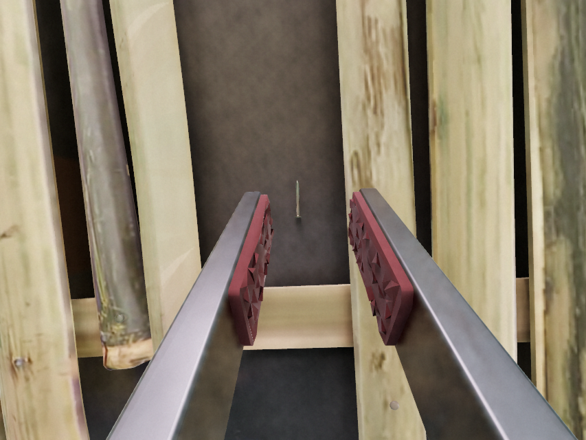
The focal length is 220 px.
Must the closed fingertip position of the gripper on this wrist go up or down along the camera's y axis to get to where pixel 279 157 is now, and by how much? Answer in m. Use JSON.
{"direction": "up", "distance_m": 0.033}

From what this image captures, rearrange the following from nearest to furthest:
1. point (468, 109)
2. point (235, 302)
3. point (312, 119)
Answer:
point (235, 302) → point (468, 109) → point (312, 119)

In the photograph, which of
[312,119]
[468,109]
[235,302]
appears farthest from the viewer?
[312,119]

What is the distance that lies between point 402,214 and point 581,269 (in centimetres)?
7.9

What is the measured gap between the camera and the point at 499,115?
9.5 cm

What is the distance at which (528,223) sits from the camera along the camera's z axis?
102 millimetres

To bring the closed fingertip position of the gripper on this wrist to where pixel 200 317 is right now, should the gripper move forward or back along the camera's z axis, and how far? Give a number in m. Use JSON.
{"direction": "back", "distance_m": 0.042}

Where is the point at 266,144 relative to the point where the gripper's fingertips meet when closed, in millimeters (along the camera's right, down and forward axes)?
(-20, -40, 49)

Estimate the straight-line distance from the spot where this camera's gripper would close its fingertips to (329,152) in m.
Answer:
0.061

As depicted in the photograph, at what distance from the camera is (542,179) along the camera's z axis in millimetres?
97

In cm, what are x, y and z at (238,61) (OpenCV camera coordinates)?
(-3.0, -8.8, 12.4)

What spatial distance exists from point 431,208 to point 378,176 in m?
0.030

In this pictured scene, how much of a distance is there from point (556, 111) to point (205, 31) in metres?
0.174

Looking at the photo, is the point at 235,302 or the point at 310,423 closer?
the point at 235,302

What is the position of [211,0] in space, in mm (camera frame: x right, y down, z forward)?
(-45, -121, 124)

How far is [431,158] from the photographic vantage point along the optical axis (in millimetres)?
100

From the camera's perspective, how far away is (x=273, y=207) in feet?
0.410

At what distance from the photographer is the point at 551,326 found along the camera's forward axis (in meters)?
0.097

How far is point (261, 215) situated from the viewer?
2.37 inches

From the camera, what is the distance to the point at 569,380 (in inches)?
3.79

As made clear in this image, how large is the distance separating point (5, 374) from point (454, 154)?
21.6 centimetres

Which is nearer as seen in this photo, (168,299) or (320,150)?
(168,299)

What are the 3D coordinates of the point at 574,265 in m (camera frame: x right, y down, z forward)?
(0.121, 0.020, 0.095)

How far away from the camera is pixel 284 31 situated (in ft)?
0.402

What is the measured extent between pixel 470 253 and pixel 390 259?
3.13 inches

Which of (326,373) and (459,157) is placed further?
(326,373)

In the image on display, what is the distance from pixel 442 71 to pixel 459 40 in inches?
0.54
